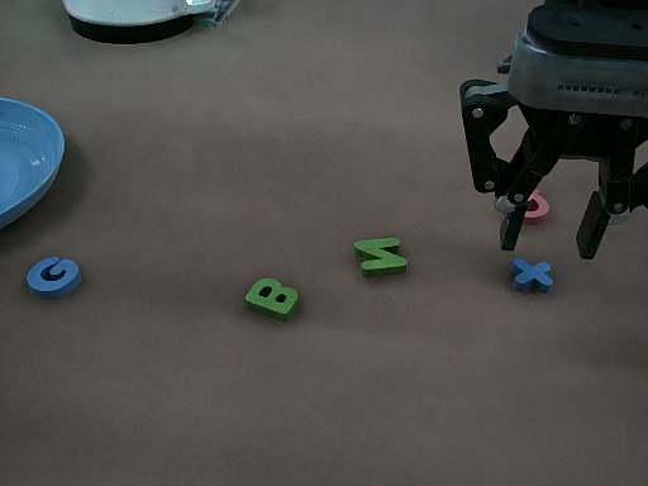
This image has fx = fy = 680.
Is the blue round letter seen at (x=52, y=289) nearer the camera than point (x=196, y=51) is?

Yes.

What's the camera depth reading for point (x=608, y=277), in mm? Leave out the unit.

465

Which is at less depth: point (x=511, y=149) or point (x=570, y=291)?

point (x=570, y=291)

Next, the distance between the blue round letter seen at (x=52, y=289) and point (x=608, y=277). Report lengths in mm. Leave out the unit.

369

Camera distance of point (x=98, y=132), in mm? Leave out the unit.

594

